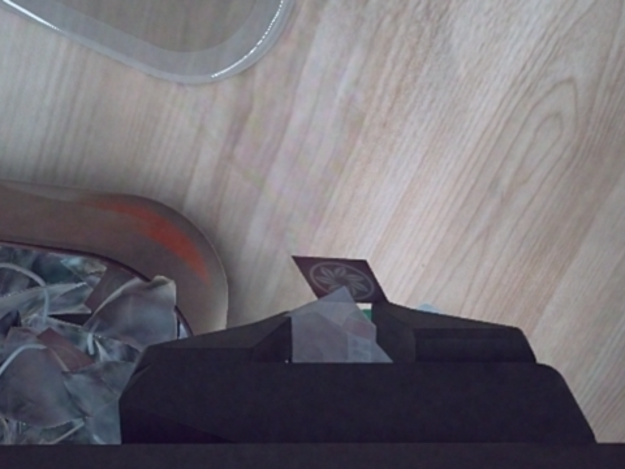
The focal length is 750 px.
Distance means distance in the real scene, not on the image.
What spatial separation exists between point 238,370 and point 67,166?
0.681ft

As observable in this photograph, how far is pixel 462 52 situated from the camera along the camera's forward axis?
0.282 metres

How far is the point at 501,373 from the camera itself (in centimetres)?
11.7

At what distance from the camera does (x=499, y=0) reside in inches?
10.85

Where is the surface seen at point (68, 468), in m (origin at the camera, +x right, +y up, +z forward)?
(-0.031, -0.030, 0.096)

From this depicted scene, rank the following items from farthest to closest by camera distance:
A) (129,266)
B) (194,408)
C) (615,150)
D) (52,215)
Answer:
1. (615,150)
2. (52,215)
3. (129,266)
4. (194,408)

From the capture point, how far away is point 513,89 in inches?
11.26

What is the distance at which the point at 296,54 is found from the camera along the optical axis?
0.284 m

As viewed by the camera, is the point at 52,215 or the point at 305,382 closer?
the point at 305,382

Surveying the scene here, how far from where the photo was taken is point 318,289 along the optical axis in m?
0.189

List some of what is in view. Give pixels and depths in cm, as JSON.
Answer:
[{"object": "mesh tea bag", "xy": [12, 309], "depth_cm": 25.6}, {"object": "brown tea box", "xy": [90, 218], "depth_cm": 27.1}]

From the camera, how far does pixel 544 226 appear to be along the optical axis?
0.996 ft

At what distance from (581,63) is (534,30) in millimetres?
22

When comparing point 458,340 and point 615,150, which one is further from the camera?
point 615,150

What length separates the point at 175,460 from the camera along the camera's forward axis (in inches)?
3.83

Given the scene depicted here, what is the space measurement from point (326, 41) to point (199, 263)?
0.317ft

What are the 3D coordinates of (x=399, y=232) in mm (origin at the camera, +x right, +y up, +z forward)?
(36, 1, 306)

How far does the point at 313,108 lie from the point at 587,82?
0.347ft
